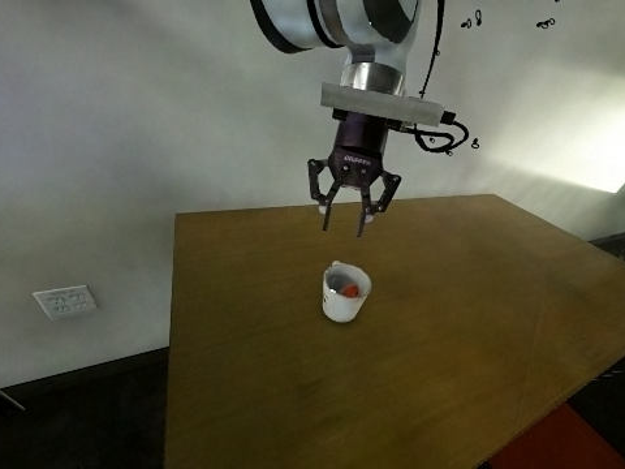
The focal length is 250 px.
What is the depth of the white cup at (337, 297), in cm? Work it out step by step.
Actual size ≈ 11.8 cm
Edge pixels: (326, 316), (356, 267)
Size in the image = √((356 − 326)² + (316 − 267)²) = 57 px
Depth = focal length × actual size / size in the image = 250 × 11.8 / 57 = 51.8 cm
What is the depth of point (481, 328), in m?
0.57
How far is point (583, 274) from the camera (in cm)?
83.4
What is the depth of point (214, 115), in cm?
64.3
